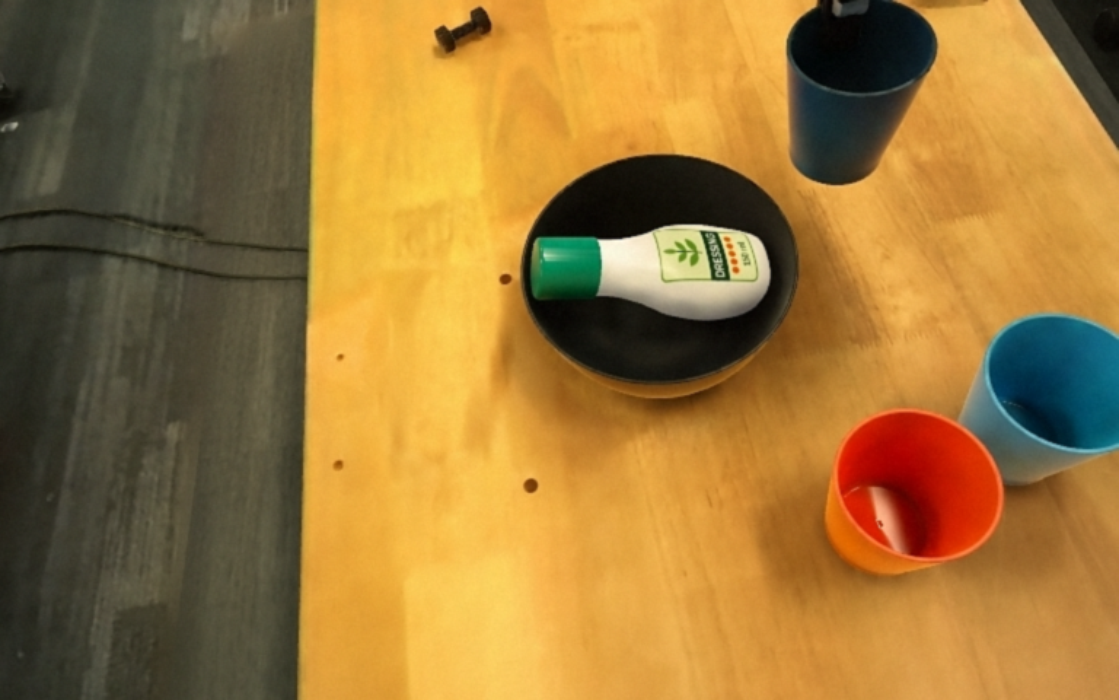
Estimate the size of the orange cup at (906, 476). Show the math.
Actual span: about 7.9 cm
Edges: (891, 409), (928, 567)
Span in the image = sqrt((928 - 891)^2 + (567 - 409)^2) = 162 px
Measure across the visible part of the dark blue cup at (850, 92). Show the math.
Actual span: about 6.8 cm
Edges: (786, 92), (917, 92)
Span in the image = 917 - 786 = 131 px
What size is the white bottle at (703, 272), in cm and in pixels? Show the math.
Actual span: about 10.7 cm
Edges: (602, 270), (770, 274)
Span in the image = sqrt((770 - 602)^2 + (274 - 270)^2) = 168 px
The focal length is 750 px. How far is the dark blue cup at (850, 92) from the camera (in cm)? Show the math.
Depth = focal length * actual span / span in the image = 750 * 6.8 / 131 = 38.9 cm
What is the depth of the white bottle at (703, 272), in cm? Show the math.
Depth = focal length * actual span / span in the image = 750 * 10.7 / 168 = 47.8 cm
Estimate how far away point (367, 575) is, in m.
0.468
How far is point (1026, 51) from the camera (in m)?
0.586
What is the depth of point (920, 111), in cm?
57.5
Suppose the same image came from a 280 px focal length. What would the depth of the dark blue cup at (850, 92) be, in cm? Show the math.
Depth = focal length * actual span / span in the image = 280 * 6.8 / 131 = 14.5 cm
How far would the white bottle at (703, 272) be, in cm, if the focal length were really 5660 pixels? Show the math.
Depth = focal length * actual span / span in the image = 5660 * 10.7 / 168 = 360.5 cm
